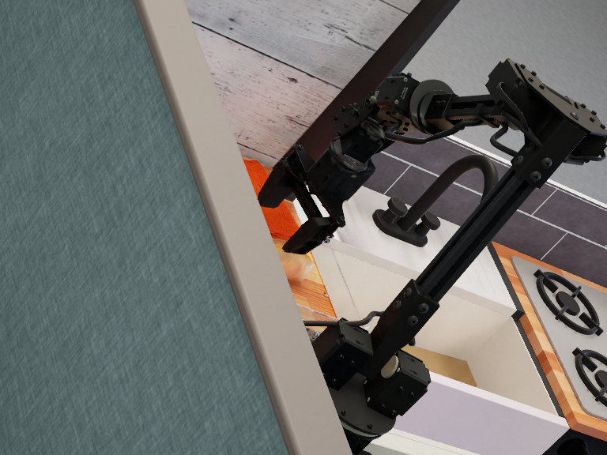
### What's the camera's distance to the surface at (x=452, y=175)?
approx. 2.17 m

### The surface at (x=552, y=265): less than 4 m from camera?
yes

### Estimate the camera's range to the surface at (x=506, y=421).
approx. 2.13 m

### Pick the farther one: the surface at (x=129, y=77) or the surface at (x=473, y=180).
the surface at (x=473, y=180)

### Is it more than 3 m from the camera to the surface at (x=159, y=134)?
no

